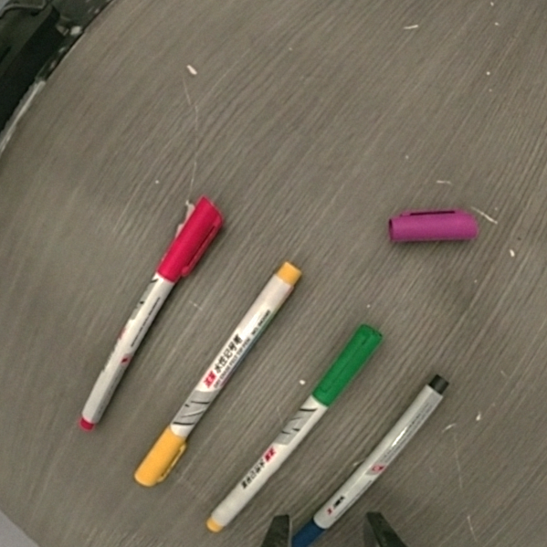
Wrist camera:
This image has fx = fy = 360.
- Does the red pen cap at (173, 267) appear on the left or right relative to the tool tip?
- left
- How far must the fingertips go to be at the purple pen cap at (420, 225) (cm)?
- 14.2 cm
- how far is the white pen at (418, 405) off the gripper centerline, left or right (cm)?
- 4.5 cm to the right
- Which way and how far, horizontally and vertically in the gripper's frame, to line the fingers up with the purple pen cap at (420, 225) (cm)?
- 4.2 cm to the right; 13.4 cm up
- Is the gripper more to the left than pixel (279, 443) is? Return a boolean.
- false
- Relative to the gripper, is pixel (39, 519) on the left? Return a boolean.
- true
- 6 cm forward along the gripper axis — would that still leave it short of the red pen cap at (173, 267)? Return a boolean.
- false
